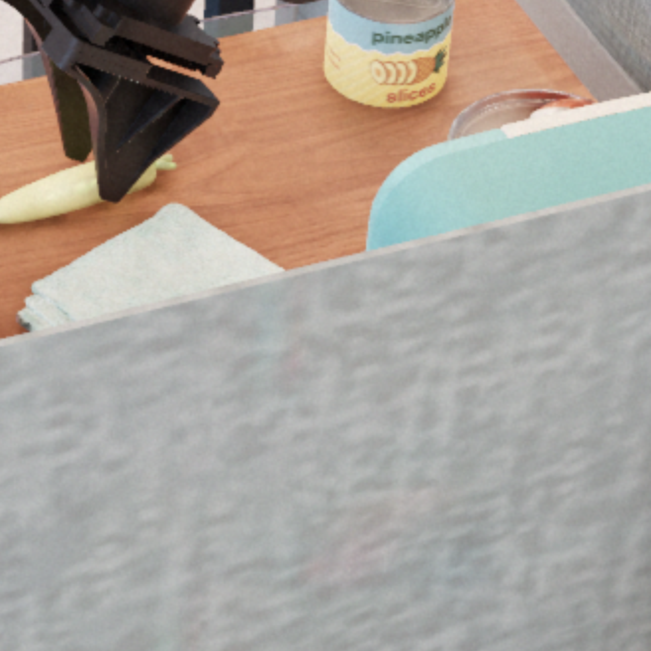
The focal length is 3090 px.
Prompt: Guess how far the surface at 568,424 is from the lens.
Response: 1.35 metres

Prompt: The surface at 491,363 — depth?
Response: 1.30 metres

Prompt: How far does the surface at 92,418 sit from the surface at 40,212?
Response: 0.34 metres

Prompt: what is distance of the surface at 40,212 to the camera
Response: 1.54 metres

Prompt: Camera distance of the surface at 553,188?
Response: 1.34 metres

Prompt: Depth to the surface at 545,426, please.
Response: 1.34 metres

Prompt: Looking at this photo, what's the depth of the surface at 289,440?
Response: 1.28 metres

